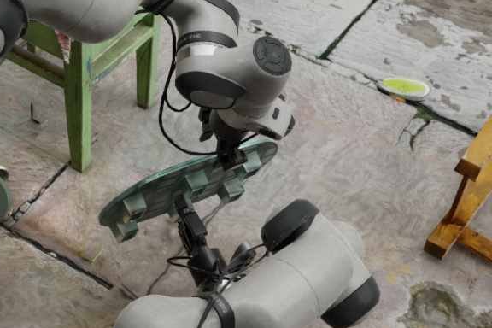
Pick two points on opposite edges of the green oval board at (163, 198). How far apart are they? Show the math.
Actual size ≈ 39.6 cm
Edge pixels: (99, 222), (272, 158)
Apparent size = √((272 - 99)² + (222 - 158)²) = 184 px
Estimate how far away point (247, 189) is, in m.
2.39
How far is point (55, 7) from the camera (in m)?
1.28
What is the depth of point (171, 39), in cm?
274.0
